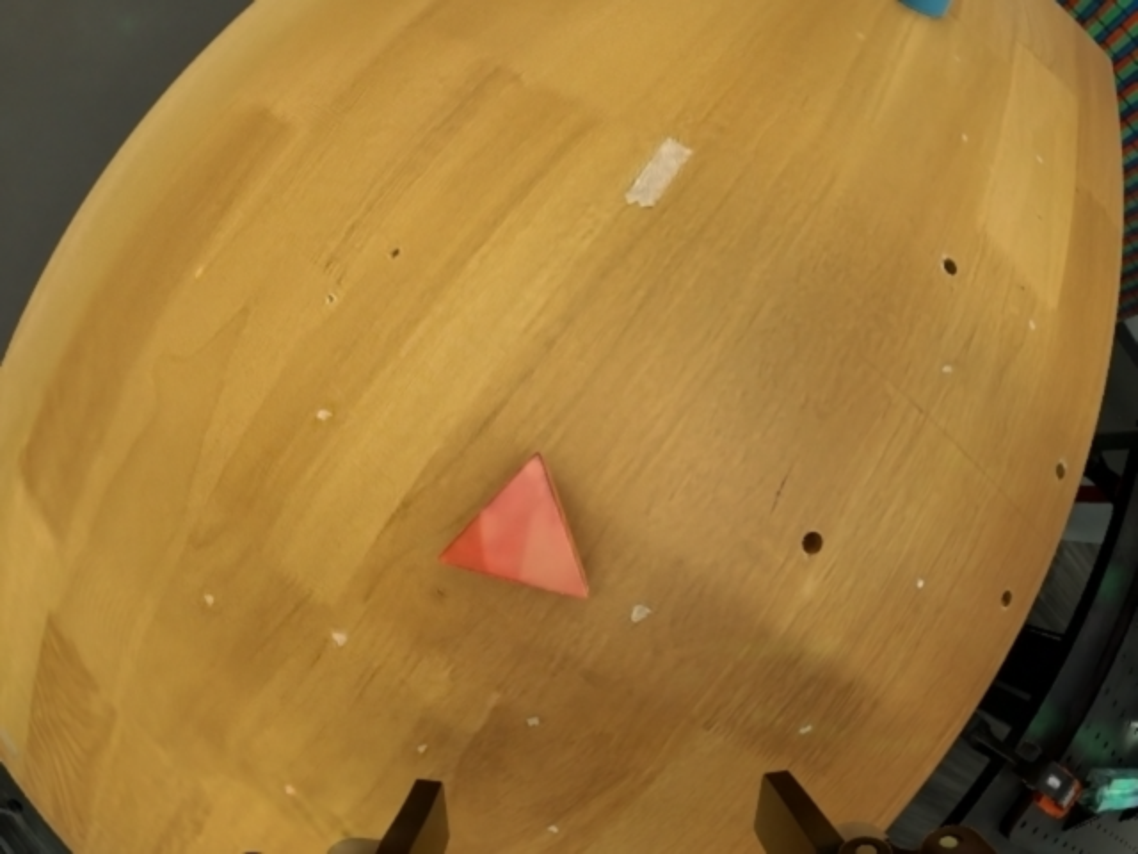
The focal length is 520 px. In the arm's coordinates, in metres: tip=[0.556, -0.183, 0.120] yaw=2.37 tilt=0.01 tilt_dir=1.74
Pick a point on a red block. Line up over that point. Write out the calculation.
Red block: at (528, 531)
Going straight down, the gripper lands at: (591, 700)
Gap right in the picture ≈ -0.022 m
Gap up in the picture ≈ 0.075 m
Picture right, in the arm's axes = (cos(yaw), sin(yaw)) = (cos(2.37), sin(2.37)) = (-0.717, 0.697)
Picture up, in the arm's axes = (-sin(yaw), cos(yaw)) = (-0.697, -0.717)
Move = gap right · picture right + gap up · picture up = -0.022 · (-0.717, 0.697) + 0.075 · (-0.697, -0.717) = (-0.037, -0.069) m
Goal = tip + move = (0.556, -0.183) + (-0.037, -0.069) = (0.519, -0.252) m
Length of the move = √((-0.037)² + (-0.069)²) = 0.078 m
Lined up before moving (within 0.02 m)? 0.078 ≥ 0.02, so no
